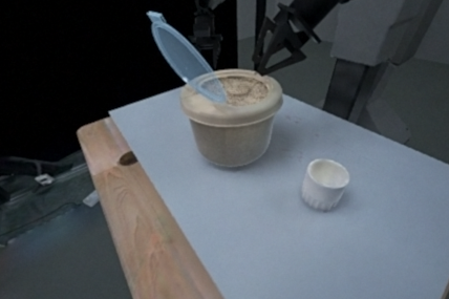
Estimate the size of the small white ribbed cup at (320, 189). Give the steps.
Physical span: about 8.7 cm
Edge pixels: (312, 206), (334, 161)
Span in pixels = sqrt((334 - 312)^2 + (206 - 161)^2) = 50 px
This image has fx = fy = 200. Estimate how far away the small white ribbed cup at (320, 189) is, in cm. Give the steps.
Depth = focal length * physical span / span in pixels = 200 * 8.7 / 50 = 34.8 cm
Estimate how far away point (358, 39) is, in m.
0.680
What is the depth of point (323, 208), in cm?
34.7
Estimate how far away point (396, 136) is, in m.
0.943
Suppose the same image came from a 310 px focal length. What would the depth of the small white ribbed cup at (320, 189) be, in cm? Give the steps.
Depth = focal length * physical span / span in pixels = 310 * 8.7 / 50 = 53.9 cm
